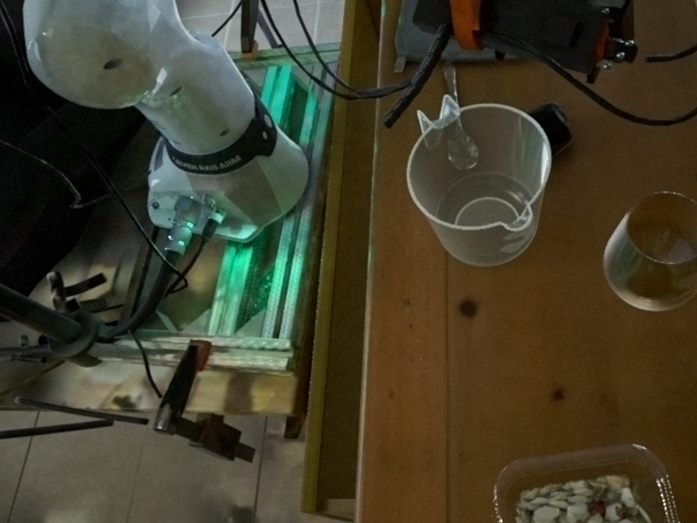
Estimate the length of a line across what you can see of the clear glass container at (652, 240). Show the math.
Real size ≈ 10.7 cm
Edges: (633, 305), (687, 197)
Size in pixels = √((687 − 633)² + (305 − 197)²) = 121 px
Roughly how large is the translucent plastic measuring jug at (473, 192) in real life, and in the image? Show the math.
Real size ≈ 15.4 cm
Edges: (461, 260), (490, 104)
Size in pixels = √((490 − 461)² + (260 − 104)²) = 159 px
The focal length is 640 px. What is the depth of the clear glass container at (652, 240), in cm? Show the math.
Distance from the camera = focal length × real size ÷ size in pixels = 640 × 10.7 ÷ 121 = 56.6 cm
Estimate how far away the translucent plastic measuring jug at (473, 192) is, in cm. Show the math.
Distance from the camera = focal length × real size ÷ size in pixels = 640 × 15.4 ÷ 159 = 62.0 cm
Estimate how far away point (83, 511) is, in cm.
152.8
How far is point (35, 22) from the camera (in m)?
0.485
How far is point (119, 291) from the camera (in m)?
0.873
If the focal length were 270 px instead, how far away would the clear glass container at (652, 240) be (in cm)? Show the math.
Distance from the camera = focal length × real size ÷ size in pixels = 270 × 10.7 ÷ 121 = 23.9 cm
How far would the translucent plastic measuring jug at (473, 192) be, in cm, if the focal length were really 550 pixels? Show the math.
Distance from the camera = focal length × real size ÷ size in pixels = 550 × 15.4 ÷ 159 = 53.3 cm
